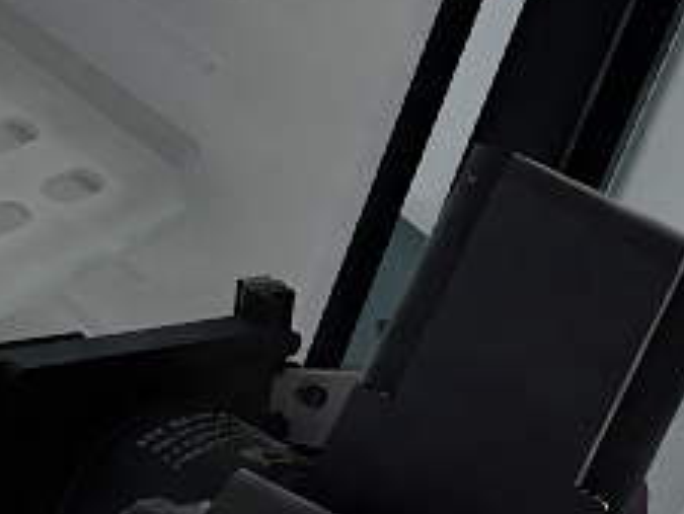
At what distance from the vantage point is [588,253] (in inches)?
22.24

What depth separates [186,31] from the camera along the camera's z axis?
2.799 ft

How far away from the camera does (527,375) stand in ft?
1.853

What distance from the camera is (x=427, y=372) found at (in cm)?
56.7

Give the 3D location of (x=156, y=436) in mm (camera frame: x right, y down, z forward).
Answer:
(-37, 36, 636)

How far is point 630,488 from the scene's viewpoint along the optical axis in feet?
1.954

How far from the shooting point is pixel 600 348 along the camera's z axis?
564mm

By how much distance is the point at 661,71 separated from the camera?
0.831m

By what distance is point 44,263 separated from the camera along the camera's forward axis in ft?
2.710

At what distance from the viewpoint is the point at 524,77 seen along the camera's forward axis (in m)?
0.815

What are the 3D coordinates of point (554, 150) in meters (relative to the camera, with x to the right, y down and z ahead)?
(0.054, -0.027, 0.822)
